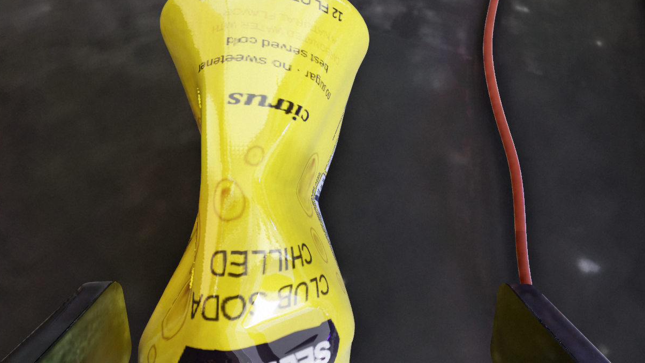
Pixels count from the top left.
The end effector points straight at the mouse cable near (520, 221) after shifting 7.8 centimetres to the right and 0.2 centimetres up.
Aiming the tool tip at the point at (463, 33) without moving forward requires 6.8 centimetres to the right and 7.3 centimetres up.
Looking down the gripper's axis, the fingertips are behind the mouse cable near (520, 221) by 4.1 centimetres.
